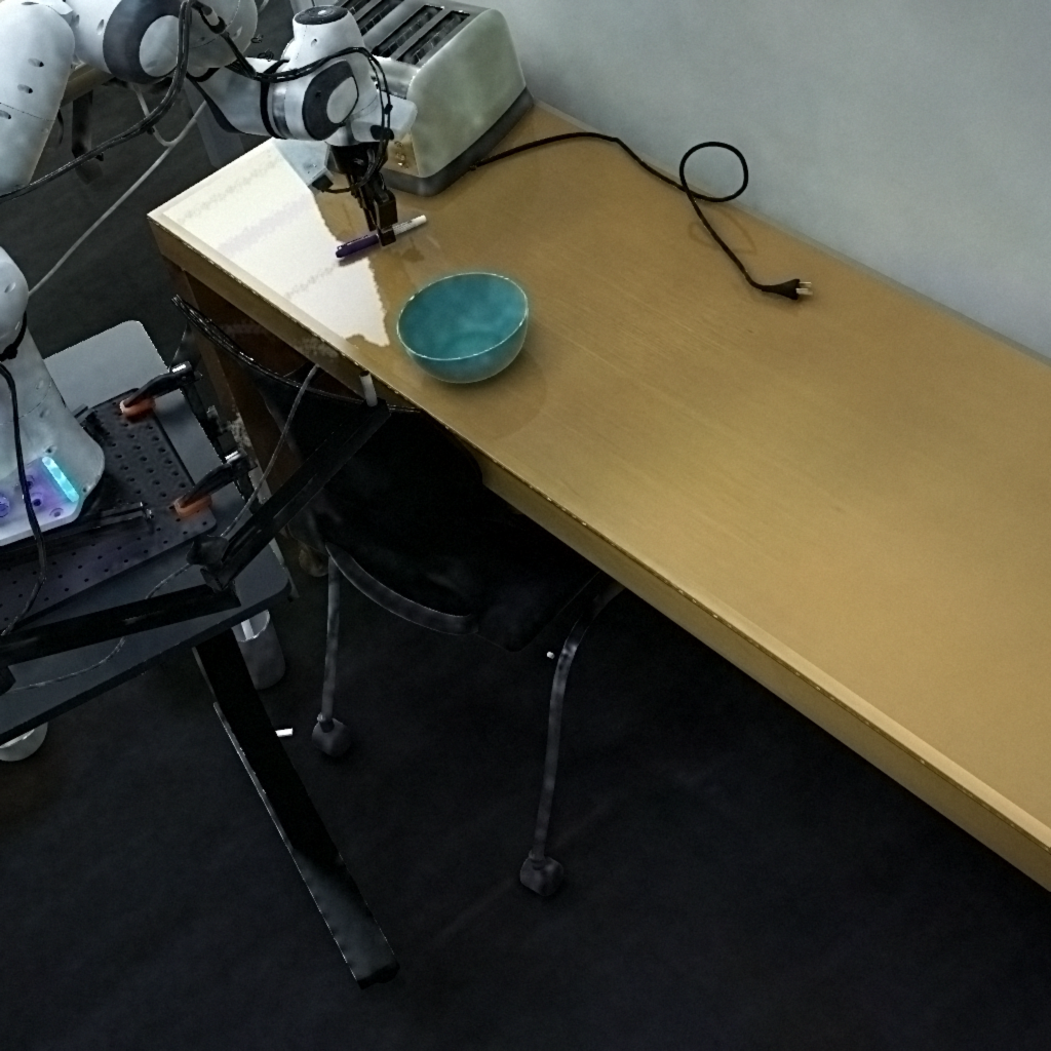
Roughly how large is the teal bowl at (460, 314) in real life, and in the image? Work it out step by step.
Actual span ≈ 17.3 cm
Opposite edges: (397, 327), (527, 327)
Span in the image = 527 − 397 = 130 px
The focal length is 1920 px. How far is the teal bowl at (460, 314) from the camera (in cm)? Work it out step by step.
Depth = focal length × actual span ÷ span in the image = 1920 × 17.3 ÷ 130 = 255.5 cm
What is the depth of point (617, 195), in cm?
268.2
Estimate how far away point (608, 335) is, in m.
2.48
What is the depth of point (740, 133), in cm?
258.5
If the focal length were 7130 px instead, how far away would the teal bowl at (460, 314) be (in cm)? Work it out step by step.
Depth = focal length × actual span ÷ span in the image = 7130 × 17.3 ÷ 130 = 948.8 cm
